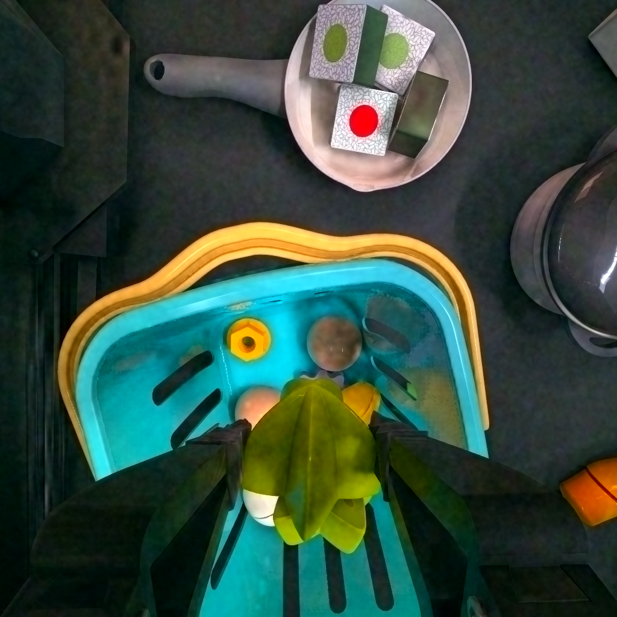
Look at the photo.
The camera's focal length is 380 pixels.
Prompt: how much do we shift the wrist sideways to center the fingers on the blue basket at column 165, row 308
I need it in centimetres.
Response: Approximately 6.2 centimetres left.

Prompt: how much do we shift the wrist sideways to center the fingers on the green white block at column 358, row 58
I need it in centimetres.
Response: Approximately 2.8 centimetres right.

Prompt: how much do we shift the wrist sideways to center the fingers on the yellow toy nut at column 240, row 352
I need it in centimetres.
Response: Approximately 5.2 centimetres left.

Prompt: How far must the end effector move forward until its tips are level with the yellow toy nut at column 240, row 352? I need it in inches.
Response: 5.3 inches or so.

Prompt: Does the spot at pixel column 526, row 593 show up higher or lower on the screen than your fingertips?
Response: The spot at pixel column 526, row 593 is lower in the shot.

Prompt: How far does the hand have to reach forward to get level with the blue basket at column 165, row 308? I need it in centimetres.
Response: 2.8 centimetres from the fingertips.

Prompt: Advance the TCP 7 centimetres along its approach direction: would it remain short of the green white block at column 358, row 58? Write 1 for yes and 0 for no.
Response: 1

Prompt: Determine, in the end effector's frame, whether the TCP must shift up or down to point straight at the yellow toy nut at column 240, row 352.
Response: Go down.

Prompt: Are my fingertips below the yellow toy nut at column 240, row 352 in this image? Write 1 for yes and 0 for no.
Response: 1.

